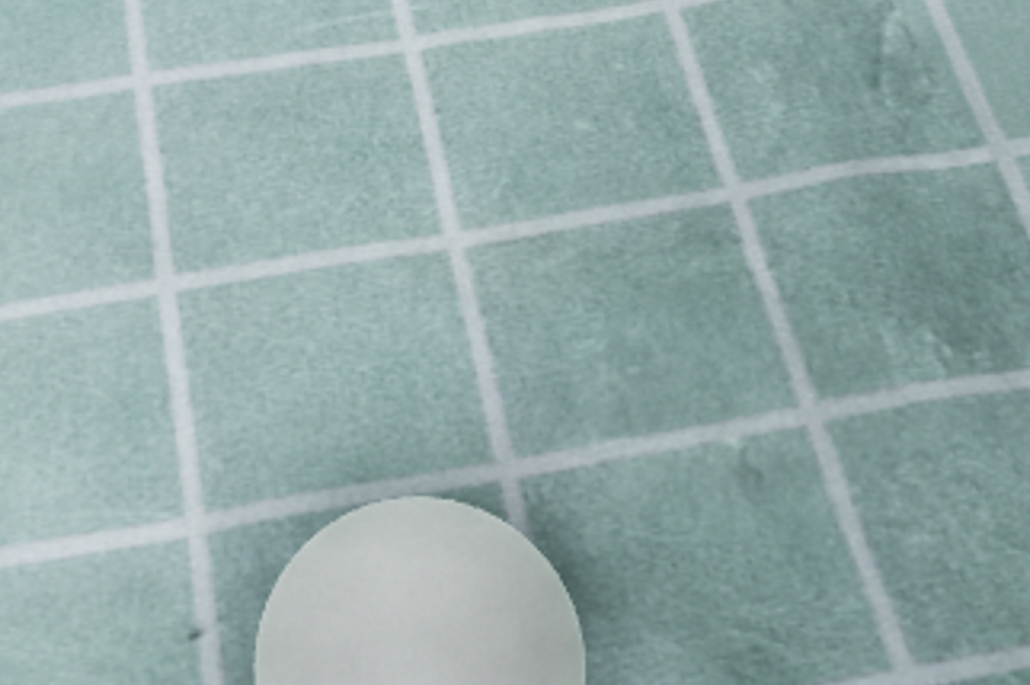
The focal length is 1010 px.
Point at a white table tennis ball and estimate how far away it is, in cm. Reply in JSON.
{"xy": [475, 648], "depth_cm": 10.6}
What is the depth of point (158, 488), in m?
0.154
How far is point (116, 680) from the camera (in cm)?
14.2
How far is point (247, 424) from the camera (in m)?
0.156
